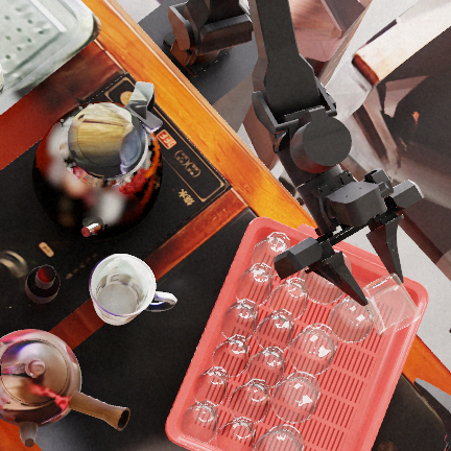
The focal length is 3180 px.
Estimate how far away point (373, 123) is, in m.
4.308
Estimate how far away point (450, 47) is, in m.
4.368
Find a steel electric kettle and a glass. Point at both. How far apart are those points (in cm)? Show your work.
Steel electric kettle: at (67, 190), depth ≈ 376.0 cm
Glass: at (398, 314), depth ≈ 363.3 cm
Offset in the image plane ≈ 41.7 cm
Depth offset = 376.0 - 363.3 = 12.7 cm
Distance = sqrt(offset in the image plane^2 + depth offset^2) = sqrt(41.7^2 + 12.7^2) = 43.6 cm
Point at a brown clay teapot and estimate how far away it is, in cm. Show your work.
Position in the image: (55, 405)
Edge pixels: (18, 425), (79, 367)
Apparent span = sqrt((79 - 18)^2 + (425 - 367)^2) = 84 px
Real span ≈ 10.0 cm
Depth = focal length * real span / apparent span = 3180 * 10.0 / 84 = 378.6 cm
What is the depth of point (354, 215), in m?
3.577
